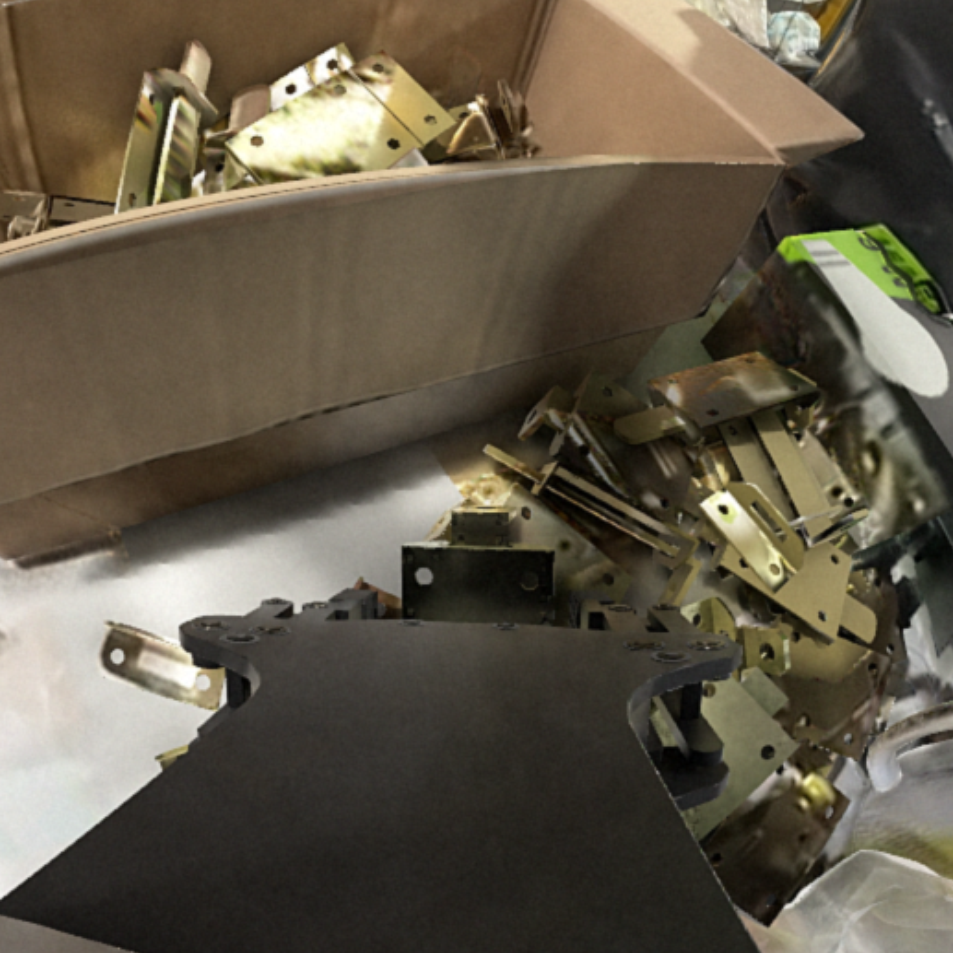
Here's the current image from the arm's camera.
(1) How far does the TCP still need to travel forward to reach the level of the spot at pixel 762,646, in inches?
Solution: Approx. 1.0in.
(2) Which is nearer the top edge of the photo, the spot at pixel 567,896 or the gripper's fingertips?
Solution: The gripper's fingertips.
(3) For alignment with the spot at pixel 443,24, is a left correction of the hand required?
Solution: Yes.
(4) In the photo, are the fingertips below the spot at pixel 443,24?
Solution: Yes.
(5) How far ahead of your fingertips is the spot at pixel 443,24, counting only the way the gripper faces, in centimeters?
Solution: Approx. 2.6cm.
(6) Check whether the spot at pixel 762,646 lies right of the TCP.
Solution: Yes.
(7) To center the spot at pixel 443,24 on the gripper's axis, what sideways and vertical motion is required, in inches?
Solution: Left 0.6in, up 8.4in.
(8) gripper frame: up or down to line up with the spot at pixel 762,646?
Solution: Down.
